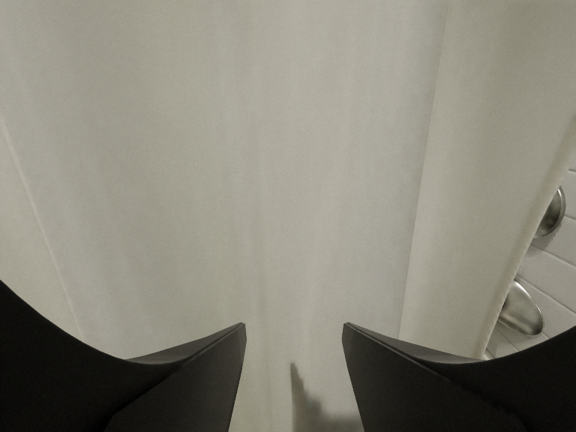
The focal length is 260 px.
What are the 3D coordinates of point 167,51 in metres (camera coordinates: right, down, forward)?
(-0.074, -0.101, 0.160)

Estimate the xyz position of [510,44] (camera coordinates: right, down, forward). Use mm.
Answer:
(156, -121, 183)

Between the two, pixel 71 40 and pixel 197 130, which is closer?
pixel 71 40

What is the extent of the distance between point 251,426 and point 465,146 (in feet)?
1.282

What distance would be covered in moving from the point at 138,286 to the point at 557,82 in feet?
0.947

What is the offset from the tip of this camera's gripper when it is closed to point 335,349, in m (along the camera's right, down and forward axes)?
(0.030, 0.041, 0.062)

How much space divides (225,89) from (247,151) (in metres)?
0.047

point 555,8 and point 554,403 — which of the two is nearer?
point 554,403

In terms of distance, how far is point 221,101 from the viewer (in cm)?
19.6

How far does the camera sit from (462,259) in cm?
23.4

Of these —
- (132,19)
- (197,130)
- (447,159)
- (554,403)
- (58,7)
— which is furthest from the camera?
(447,159)

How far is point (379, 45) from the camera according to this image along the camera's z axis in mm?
113

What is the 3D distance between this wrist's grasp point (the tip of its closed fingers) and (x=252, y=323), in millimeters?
168

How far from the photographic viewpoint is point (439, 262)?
0.864 ft

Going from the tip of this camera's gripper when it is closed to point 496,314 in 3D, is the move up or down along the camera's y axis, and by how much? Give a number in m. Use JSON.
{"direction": "down", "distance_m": 0.019}

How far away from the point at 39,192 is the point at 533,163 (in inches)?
11.46

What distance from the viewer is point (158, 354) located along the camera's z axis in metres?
0.062

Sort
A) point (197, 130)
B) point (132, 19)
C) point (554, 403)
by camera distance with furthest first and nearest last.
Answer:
point (197, 130) > point (132, 19) > point (554, 403)

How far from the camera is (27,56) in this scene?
0.112 metres

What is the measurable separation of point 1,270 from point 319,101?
293 mm

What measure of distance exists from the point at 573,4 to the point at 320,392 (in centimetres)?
29.9

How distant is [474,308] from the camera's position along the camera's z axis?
218 mm

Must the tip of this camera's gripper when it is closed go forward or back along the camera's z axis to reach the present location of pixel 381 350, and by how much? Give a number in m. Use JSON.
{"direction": "back", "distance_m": 0.047}

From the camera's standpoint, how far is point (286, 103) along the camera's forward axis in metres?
0.149

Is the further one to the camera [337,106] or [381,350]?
[337,106]

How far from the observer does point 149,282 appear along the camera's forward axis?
172 millimetres

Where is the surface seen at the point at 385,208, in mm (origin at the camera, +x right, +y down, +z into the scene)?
(52, -4, 139)
